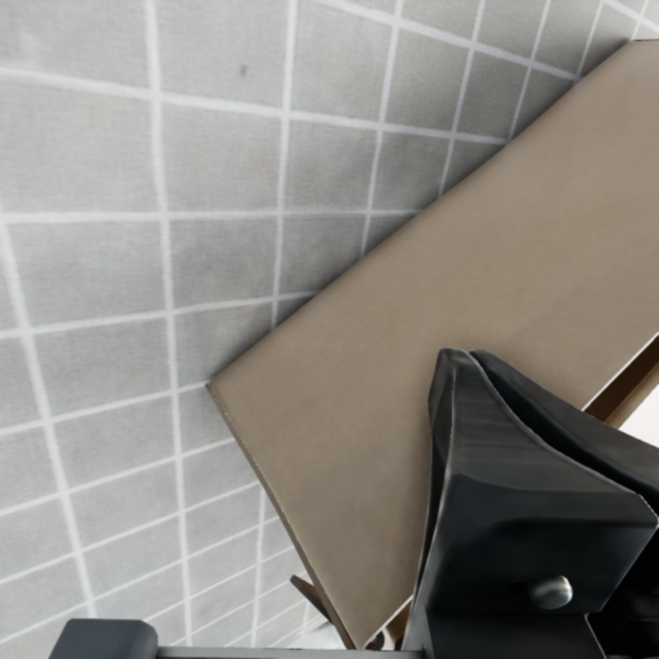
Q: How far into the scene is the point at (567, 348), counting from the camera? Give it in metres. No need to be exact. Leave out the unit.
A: 0.13
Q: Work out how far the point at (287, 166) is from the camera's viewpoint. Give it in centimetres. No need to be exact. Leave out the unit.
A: 17
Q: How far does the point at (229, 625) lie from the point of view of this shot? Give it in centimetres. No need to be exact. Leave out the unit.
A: 29
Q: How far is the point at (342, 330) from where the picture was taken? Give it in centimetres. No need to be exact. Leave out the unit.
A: 18
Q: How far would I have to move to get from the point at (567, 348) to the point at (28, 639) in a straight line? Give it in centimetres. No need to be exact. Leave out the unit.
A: 27
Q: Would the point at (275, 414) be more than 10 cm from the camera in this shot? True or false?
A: True
